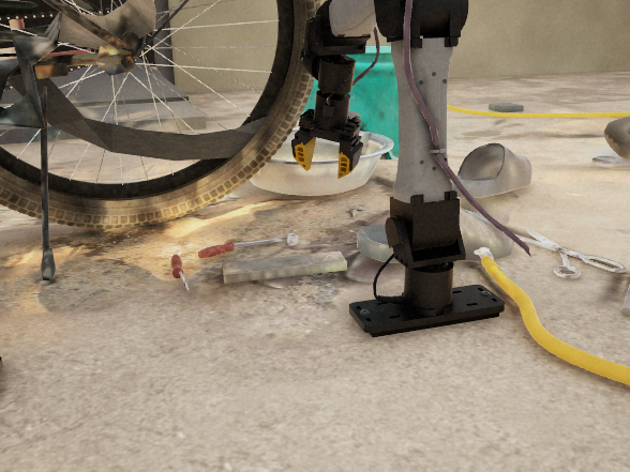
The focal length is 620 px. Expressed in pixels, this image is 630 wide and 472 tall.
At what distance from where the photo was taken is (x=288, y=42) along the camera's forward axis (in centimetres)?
113.7

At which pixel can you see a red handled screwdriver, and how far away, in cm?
(206, 252), 101.7 cm

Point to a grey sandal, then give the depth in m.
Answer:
[489, 171], 1.415 m

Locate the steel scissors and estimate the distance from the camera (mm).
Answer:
[543, 242], 1065 mm

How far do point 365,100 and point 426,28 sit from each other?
0.845 m

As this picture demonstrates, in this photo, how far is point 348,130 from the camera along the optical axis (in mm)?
1023

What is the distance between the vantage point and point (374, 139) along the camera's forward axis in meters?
1.496

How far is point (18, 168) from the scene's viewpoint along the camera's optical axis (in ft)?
3.537

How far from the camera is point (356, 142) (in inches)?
41.44

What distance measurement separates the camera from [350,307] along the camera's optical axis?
816 millimetres

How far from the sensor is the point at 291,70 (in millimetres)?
1147

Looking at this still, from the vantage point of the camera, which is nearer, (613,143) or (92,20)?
(92,20)

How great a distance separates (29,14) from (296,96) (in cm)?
46.6

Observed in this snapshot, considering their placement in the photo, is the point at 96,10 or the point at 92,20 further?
the point at 96,10

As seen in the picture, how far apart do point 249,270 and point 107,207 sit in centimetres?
37.2

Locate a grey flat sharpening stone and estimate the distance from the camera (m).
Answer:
[291,268], 0.951 m

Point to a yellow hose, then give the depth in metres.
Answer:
(610, 371), 0.678 metres

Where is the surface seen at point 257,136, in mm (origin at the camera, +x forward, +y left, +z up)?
(1199, 110, 192)

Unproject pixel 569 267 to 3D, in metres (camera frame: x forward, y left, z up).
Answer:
(0.965, -0.392, -0.048)

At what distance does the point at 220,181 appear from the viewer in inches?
47.86

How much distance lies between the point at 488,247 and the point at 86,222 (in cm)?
71.4

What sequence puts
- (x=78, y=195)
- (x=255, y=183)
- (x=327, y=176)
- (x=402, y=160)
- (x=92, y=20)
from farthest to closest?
(x=255, y=183) > (x=327, y=176) > (x=78, y=195) > (x=92, y=20) > (x=402, y=160)

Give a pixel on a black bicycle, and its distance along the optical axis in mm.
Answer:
(75, 197), 1127 mm
